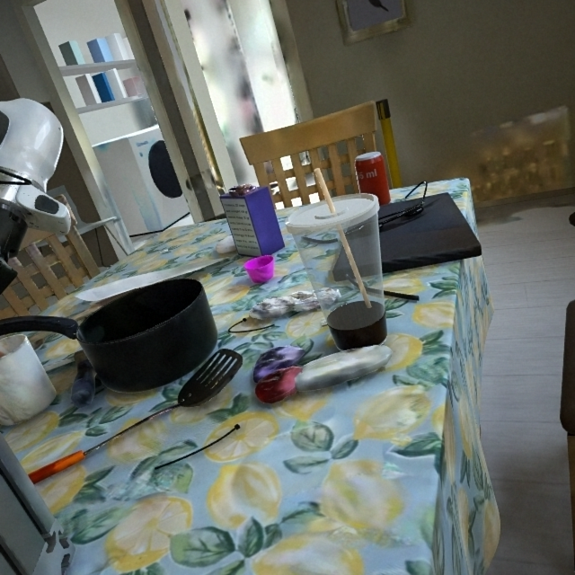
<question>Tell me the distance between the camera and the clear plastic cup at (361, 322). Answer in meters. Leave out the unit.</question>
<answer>0.571</answer>
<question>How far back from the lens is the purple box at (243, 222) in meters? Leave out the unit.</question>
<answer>1.008</answer>
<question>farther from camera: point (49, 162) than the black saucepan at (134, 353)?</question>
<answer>yes</answer>
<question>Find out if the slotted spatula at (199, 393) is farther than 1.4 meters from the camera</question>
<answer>no</answer>
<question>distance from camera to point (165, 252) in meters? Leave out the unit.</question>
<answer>1.280</answer>
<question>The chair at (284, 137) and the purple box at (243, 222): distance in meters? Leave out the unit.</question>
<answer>0.606</answer>
